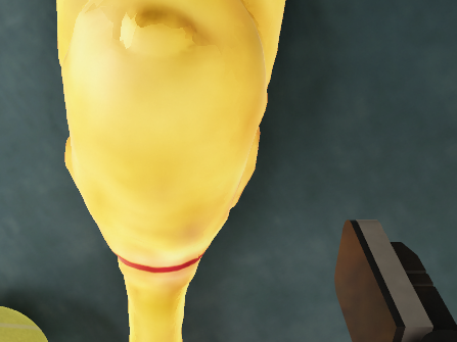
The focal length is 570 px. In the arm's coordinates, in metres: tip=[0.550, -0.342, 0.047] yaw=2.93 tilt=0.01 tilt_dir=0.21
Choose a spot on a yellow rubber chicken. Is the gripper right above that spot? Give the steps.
Yellow rubber chicken: at (185, 57)
Spot straight below the gripper: (169, 165)
Gap right in the picture: about 0.005 m
Gap up in the picture: about 0.035 m
Picture right, in the arm's axes = (cos(yaw), sin(yaw)) = (cos(2.93), sin(2.93)) = (-0.978, 0.210)
Picture up, in the arm's axes = (-sin(yaw), cos(yaw)) = (-0.210, -0.978)
Move = gap right * picture right + gap up * picture up = 0.005 * (-0.978, 0.210) + 0.035 * (-0.210, -0.978) = (-0.012, -0.033) m
Target = tip + move = (0.550, -0.342) + (-0.012, -0.033) = (0.538, -0.375) m
Length of the move = sqrt((-0.012)^2 + (-0.033)^2) = 0.035 m
Lined up (within 0.02 m)? 0.035 >= 0.02, so no
